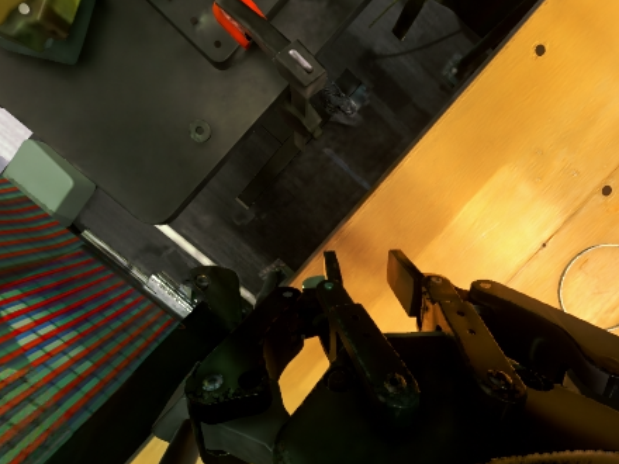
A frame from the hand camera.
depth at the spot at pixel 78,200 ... 98.8 cm
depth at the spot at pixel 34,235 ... 79.2 cm
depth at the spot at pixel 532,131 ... 23.9 cm
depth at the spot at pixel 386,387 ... 6.7 cm
